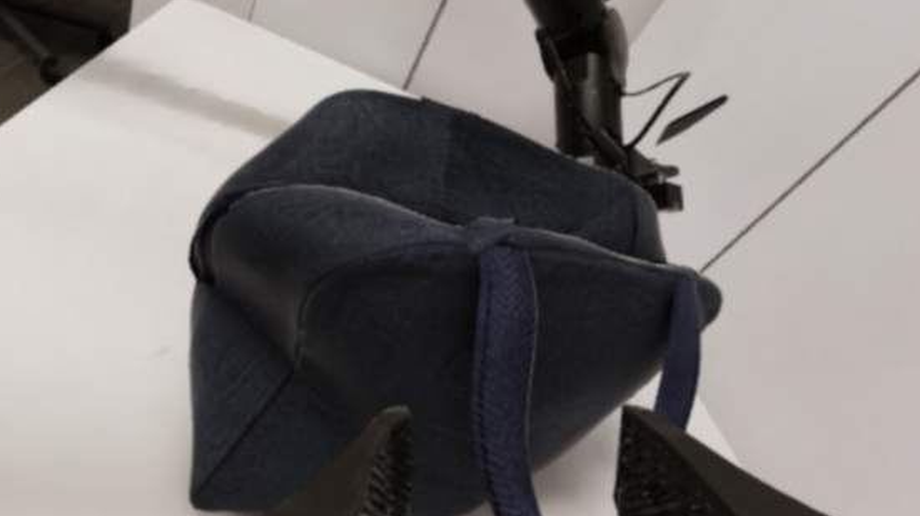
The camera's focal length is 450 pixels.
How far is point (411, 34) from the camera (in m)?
0.707
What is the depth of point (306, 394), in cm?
17.8
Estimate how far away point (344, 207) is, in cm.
13.3
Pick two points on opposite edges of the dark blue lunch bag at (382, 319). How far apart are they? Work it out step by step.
True size ≈ 21.3 cm
Endpoints: (194, 275), (696, 394)
Size in the image = √((696 − 194)² + (394 − 275)²) = 516 px
